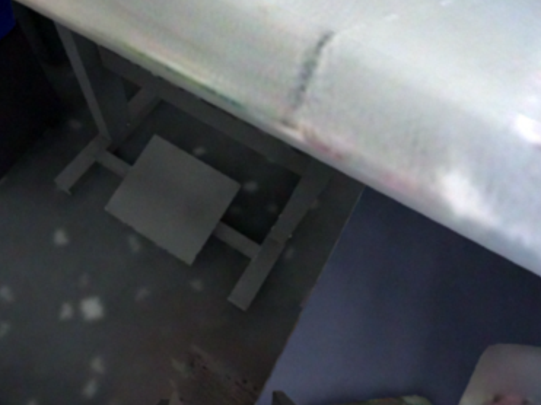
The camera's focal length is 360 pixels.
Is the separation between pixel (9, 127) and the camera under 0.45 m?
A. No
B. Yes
A

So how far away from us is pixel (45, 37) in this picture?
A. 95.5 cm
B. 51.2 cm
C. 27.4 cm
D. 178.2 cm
A

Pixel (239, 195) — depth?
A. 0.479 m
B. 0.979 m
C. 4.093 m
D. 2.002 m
B

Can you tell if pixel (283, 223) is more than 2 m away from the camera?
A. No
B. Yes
A

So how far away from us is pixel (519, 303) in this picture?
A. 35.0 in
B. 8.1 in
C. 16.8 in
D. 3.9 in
C

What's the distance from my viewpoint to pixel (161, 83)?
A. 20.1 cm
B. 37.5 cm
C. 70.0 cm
C

